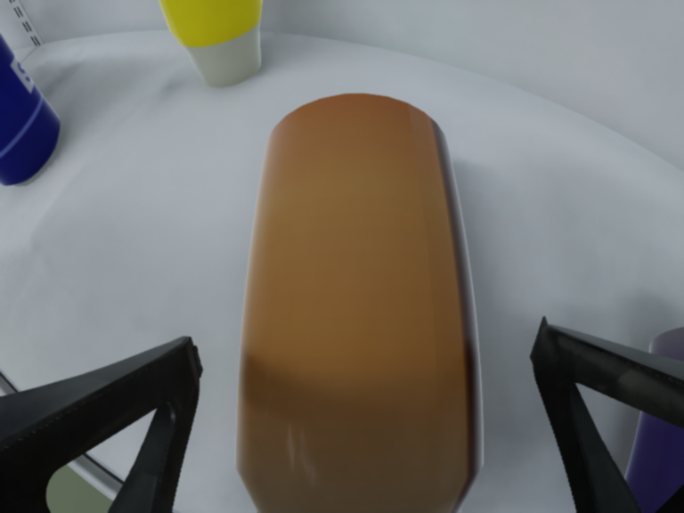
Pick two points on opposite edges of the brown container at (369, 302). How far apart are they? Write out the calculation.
Physical size ~ 5.5 cm
Endpoints: (244, 302), (474, 302)
Size in the image = 474 - 244 = 230 px
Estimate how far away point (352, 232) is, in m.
0.072
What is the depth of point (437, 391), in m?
0.062
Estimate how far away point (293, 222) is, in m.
0.078
